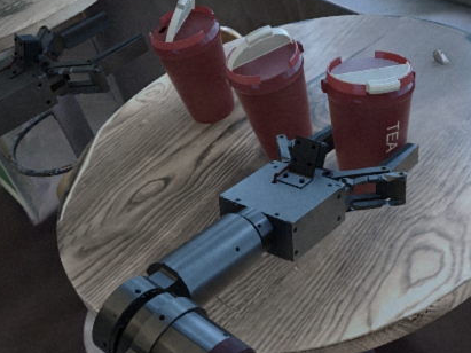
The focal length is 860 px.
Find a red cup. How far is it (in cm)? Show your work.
Location: (378, 130)
Endpoints: (332, 133), (407, 131)
Apparent size = √((407 − 332)² + (133 − 131)²) = 75 px
Actual size ≈ 7.4 cm
Depth = focal length × actual size / apparent size = 860 × 7.4 / 75 = 84.9 cm
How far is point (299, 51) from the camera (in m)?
0.95
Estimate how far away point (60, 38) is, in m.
1.01
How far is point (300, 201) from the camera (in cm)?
74.1
